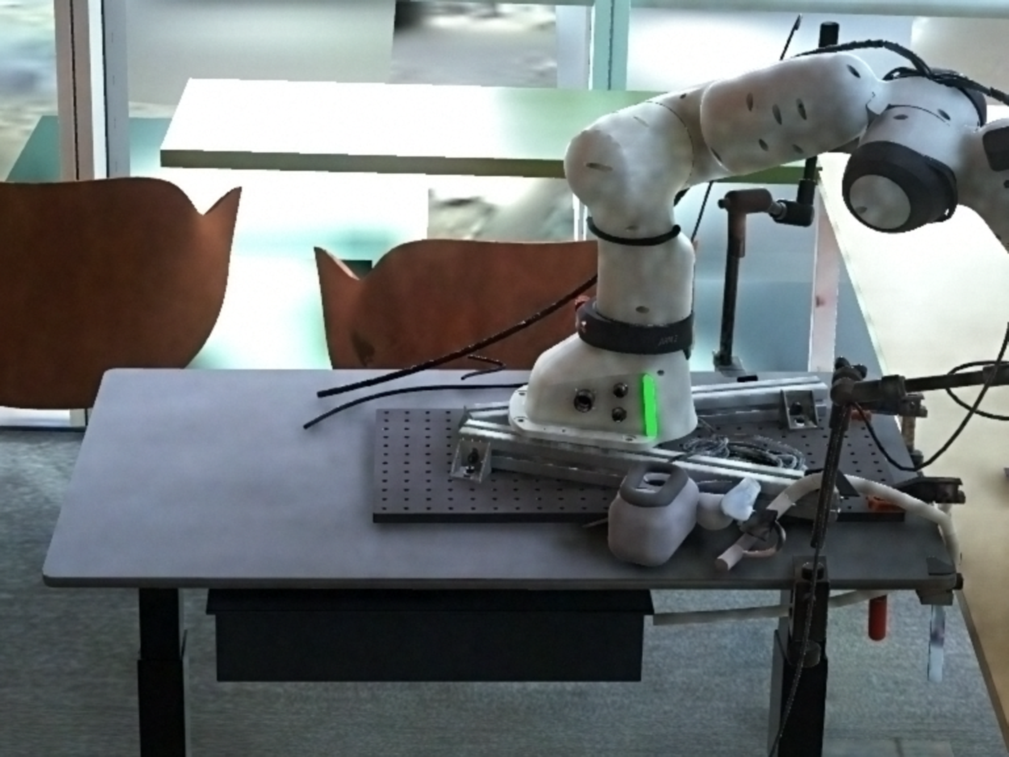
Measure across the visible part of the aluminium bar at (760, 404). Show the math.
Actual size ≈ 5.1 cm
Opposite edges: (758, 381), (762, 421)
Apparent size = √((762 − 758)² + (421 − 381)²) = 40 px
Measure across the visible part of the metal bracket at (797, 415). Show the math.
Actual size ≈ 5.5 cm
Opposite edges: (794, 389), (800, 432)
Apparent size = √((800 − 794)² + (432 − 389)²) = 43 px
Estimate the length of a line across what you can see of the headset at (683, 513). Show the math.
Actual size ≈ 18.6 cm
Opposite edges: (608, 513), (777, 513)
Apparent size = 777 − 608 = 169 px
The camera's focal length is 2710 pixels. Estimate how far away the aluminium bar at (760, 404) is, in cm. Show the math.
Distance from the camera = focal length × actual size / apparent size = 2710 × 5.1 / 40 = 345.5 cm
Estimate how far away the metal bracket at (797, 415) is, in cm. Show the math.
Distance from the camera = focal length × actual size / apparent size = 2710 × 5.5 / 43 = 346.6 cm
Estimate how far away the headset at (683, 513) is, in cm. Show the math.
Distance from the camera = focal length × actual size / apparent size = 2710 × 18.6 / 169 = 298.3 cm
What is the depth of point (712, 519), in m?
3.017
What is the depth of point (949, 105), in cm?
287.7
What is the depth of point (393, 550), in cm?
302.4
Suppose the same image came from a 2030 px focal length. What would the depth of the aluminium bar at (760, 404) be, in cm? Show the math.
Distance from the camera = focal length × actual size / apparent size = 2030 × 5.1 / 40 = 258.8 cm
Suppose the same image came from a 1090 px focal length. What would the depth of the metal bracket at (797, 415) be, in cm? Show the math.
Distance from the camera = focal length × actual size / apparent size = 1090 × 5.5 / 43 = 139.4 cm
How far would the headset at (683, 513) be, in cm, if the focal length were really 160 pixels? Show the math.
Distance from the camera = focal length × actual size / apparent size = 160 × 18.6 / 169 = 17.6 cm
